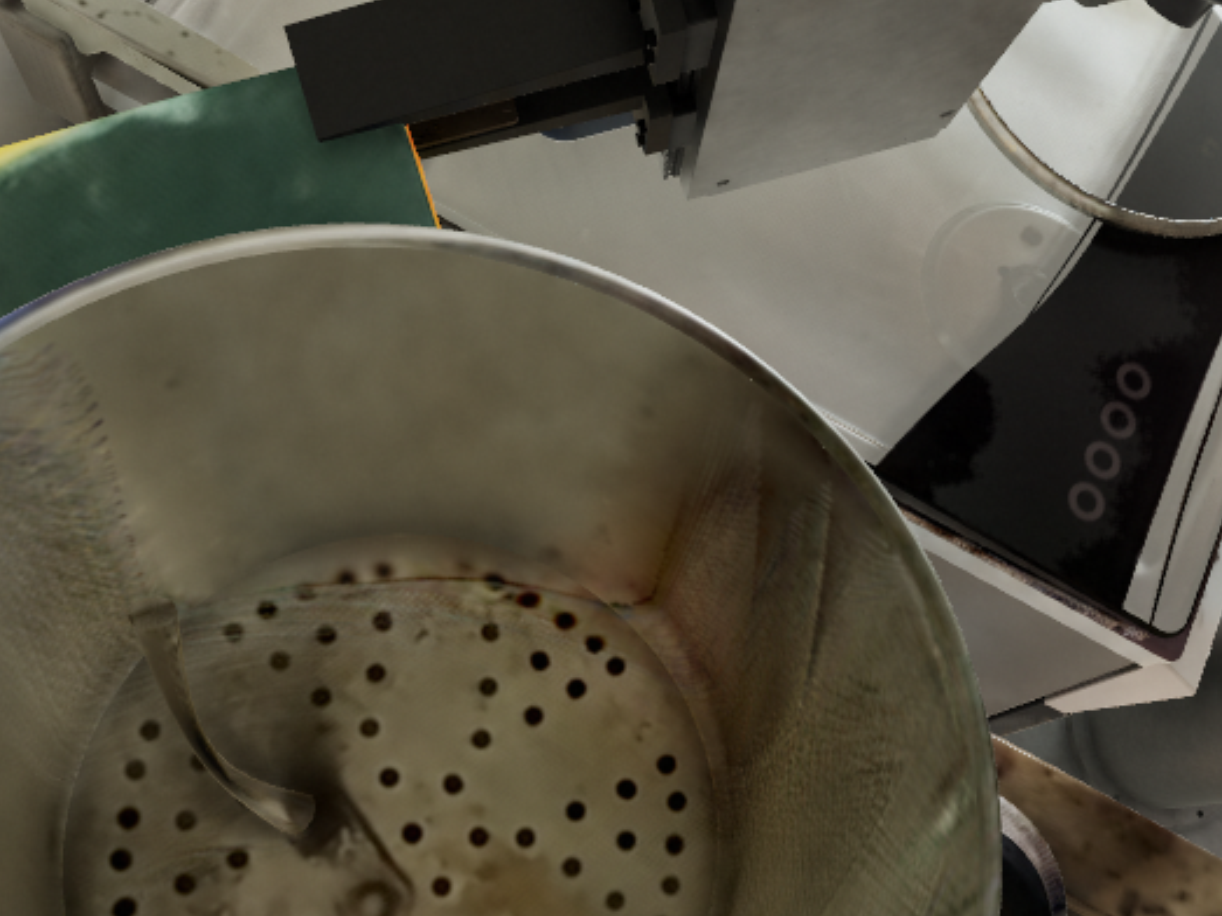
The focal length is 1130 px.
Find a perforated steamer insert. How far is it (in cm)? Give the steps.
Pixel: (314, 856)
Edges: (63, 857), (717, 857)
Span in the image = 717 − 63 = 654 px
True span ≈ 13.2 cm
Distance from the camera = focal length × true span / span in the image = 1130 × 13.2 / 654 = 22.8 cm
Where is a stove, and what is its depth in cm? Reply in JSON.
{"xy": [1005, 622], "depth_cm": 50.8}
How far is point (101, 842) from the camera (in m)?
0.224
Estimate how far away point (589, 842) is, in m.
0.243
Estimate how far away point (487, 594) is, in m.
0.251
